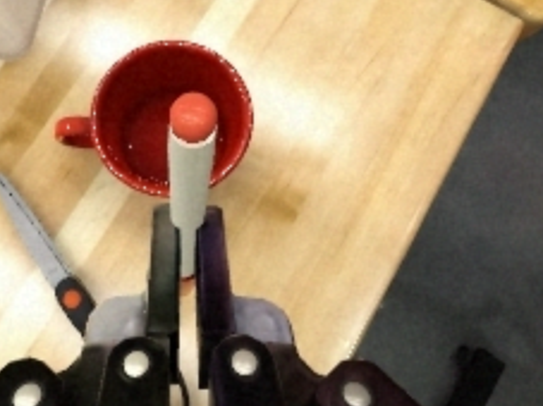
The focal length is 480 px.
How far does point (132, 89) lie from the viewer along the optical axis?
285 mm

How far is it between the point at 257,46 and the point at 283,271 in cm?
16.0

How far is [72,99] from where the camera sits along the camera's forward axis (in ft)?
1.05

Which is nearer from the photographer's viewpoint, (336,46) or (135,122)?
(135,122)

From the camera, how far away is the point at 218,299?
10.4 centimetres

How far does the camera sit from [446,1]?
375 mm

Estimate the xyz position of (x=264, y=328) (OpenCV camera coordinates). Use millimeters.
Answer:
(-3, 24, 105)

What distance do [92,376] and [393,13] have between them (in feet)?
1.15

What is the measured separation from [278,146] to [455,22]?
0.542 ft

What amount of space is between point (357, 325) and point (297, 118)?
142 millimetres

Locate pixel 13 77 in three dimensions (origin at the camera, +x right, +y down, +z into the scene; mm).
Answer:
(-188, -91, 313)

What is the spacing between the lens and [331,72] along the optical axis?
356mm

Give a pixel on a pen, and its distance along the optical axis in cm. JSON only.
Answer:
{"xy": [192, 137], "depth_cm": 7.1}

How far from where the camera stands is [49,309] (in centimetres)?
31.1

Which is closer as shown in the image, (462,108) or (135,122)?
(135,122)

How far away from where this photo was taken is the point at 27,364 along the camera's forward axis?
0.277 ft

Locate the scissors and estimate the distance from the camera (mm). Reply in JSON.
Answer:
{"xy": [72, 299], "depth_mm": 300}

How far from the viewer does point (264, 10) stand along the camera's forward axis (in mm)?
350
